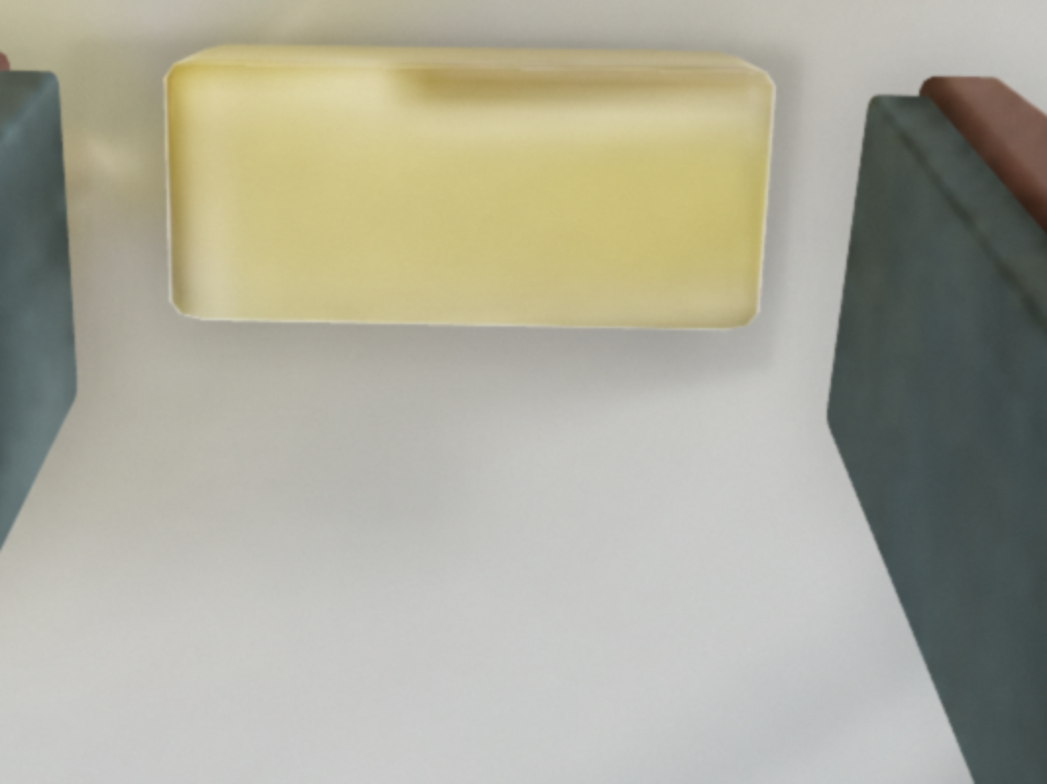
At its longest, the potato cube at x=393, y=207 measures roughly 33 mm.
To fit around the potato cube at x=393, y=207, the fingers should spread 16 mm.
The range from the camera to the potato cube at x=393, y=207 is 107 mm.
